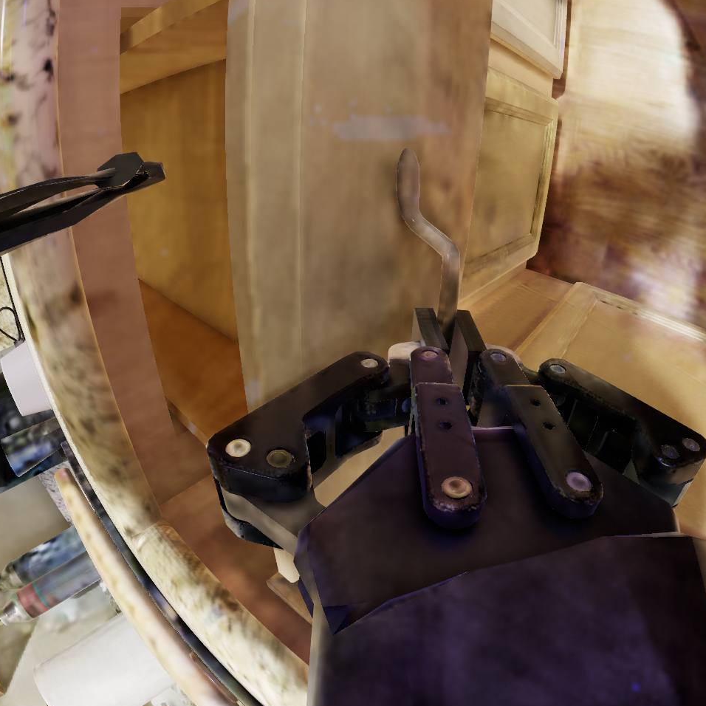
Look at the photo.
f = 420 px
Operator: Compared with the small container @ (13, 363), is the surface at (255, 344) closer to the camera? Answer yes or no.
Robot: Yes.
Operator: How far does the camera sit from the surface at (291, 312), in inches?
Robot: 5.0
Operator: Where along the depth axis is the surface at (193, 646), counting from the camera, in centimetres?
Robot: 27.9
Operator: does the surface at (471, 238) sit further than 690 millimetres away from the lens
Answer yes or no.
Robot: No.
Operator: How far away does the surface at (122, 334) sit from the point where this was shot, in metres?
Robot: 0.227
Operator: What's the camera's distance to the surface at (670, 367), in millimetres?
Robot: 470
